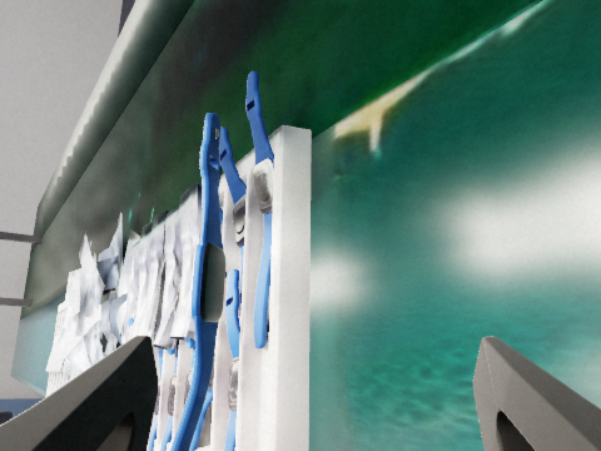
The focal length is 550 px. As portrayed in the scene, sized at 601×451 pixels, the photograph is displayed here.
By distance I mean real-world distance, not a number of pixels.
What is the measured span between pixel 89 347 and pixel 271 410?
2.279 feet

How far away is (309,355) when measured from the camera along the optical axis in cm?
44.2

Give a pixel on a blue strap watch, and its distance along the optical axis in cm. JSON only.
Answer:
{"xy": [262, 184], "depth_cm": 50.3}

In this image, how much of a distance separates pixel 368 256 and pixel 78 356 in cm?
83.1

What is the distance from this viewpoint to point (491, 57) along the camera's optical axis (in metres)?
0.31

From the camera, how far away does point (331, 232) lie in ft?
1.45

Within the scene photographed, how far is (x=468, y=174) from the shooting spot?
0.32 metres

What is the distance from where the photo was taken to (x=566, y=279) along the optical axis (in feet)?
0.82

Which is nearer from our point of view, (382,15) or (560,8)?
(560,8)

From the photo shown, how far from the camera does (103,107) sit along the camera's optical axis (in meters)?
1.72

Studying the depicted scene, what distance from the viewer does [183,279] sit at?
62.6 cm

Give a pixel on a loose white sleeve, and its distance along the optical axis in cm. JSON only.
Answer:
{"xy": [122, 298], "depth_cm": 89.0}

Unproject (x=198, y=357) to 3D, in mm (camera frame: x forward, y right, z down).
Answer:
(323, -59, 76)

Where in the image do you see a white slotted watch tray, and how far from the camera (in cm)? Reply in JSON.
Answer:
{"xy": [281, 414], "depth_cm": 42.0}

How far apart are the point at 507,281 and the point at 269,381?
223 millimetres

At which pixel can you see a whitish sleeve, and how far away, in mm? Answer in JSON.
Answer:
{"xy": [154, 296], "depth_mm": 704}

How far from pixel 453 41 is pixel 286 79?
25.0 cm

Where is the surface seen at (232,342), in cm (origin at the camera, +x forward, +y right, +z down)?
(52.0, -6.3, 10.9)

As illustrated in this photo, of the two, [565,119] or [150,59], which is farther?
[150,59]

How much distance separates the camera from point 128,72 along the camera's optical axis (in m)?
1.42
